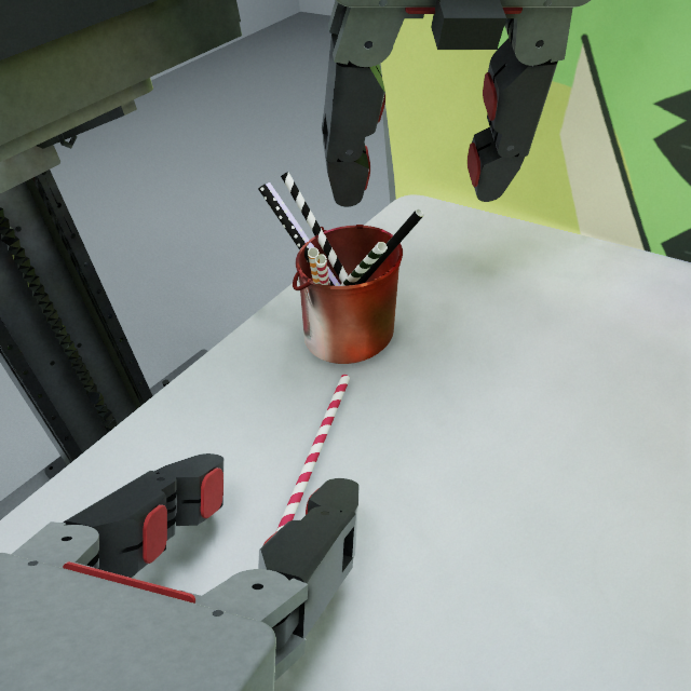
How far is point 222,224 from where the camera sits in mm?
2342

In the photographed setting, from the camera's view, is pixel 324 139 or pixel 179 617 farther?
pixel 324 139

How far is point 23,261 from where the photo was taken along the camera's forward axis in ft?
2.388

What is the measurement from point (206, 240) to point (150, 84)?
1.816 metres

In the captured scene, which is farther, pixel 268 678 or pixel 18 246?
pixel 18 246

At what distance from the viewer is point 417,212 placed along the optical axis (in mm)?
573

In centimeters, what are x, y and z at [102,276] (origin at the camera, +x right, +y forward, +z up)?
(-80.2, 218.6, 22.6)

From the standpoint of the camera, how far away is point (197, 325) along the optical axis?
1937mm

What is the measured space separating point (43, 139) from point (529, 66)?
1.129ft

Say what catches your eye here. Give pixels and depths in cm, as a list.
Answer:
- dark green striped straw (361, 267): 57.4 cm
- black dotted straw (273, 205): 64.5 cm

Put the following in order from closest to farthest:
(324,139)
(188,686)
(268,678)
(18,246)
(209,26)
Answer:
(188,686)
(268,678)
(209,26)
(324,139)
(18,246)

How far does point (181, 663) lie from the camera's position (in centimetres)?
27.9

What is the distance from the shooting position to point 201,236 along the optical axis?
2.295 metres

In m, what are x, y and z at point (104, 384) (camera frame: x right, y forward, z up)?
(-0.333, 0.915, -0.054)

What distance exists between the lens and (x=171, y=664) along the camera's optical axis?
0.278m

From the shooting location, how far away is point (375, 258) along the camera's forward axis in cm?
55.3

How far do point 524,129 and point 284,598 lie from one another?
397 mm

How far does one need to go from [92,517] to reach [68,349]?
1.502 feet
